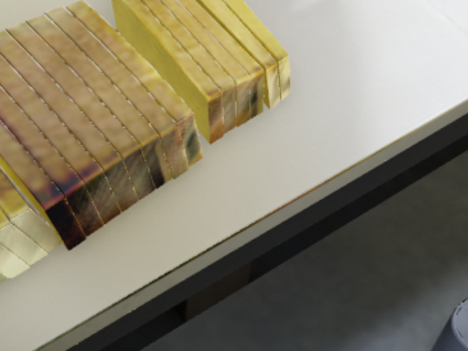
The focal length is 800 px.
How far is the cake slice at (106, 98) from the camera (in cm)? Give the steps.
Real size ≈ 11.6 cm
Edges: (40, 14), (171, 179)
Apparent size = sqrt((171 - 40)^2 + (179 - 14)^2) = 211 px
Distance = focal length * real size / apparent size = 800 * 11.6 / 211 = 44.0 cm
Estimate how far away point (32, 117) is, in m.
0.393
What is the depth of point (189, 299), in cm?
141.2
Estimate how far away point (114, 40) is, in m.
0.430
